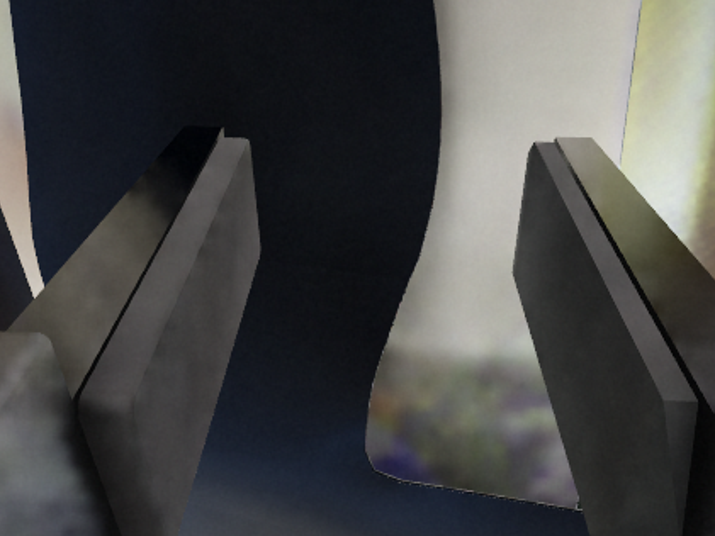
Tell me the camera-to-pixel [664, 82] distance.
It's roughly 10.7 centimeters from the lens.
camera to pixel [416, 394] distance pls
Roughly 14.5 centimeters.
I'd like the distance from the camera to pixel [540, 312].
Roughly 6.4 centimeters.
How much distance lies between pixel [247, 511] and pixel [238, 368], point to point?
Around 4.2 centimeters.
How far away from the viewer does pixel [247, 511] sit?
Roughly 13.4 centimeters from the viewpoint.
